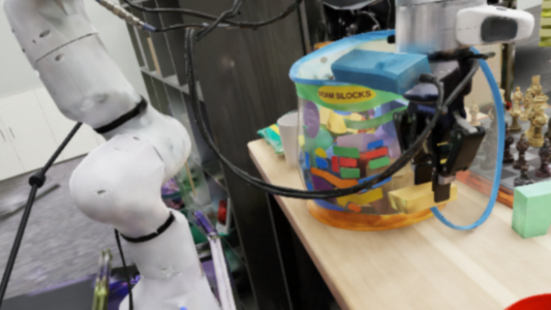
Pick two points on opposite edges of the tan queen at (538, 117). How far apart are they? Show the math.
Real size: about 10.7 cm
Edges: (535, 147), (542, 93)
Apparent size = sqrt((542 - 535)^2 + (147 - 93)^2) = 54 px
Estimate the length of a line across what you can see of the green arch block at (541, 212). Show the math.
Real size: about 8.1 cm
Edges: (536, 182), (546, 234)
Apparent size = sqrt((546 - 536)^2 + (234 - 182)^2) = 53 px
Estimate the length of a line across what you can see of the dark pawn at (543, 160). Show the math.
Real size: about 6.2 cm
Edges: (543, 142), (543, 177)
Apparent size = 177 - 142 = 35 px
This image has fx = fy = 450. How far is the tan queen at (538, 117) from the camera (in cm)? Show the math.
Distance = focal length * real size / apparent size = 450 * 10.7 / 54 = 89.2 cm
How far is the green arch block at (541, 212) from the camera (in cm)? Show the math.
Distance = focal length * real size / apparent size = 450 * 8.1 / 53 = 68.8 cm
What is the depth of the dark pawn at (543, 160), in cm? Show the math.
Distance = focal length * real size / apparent size = 450 * 6.2 / 35 = 79.7 cm
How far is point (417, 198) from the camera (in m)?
0.544
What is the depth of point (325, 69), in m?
0.915
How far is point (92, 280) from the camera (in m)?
1.148
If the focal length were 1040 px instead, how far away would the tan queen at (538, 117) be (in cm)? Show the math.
Distance = focal length * real size / apparent size = 1040 * 10.7 / 54 = 206.1 cm
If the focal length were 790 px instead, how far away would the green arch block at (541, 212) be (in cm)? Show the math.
Distance = focal length * real size / apparent size = 790 * 8.1 / 53 = 120.7 cm
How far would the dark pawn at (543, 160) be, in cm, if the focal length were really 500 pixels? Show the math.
Distance = focal length * real size / apparent size = 500 * 6.2 / 35 = 88.6 cm
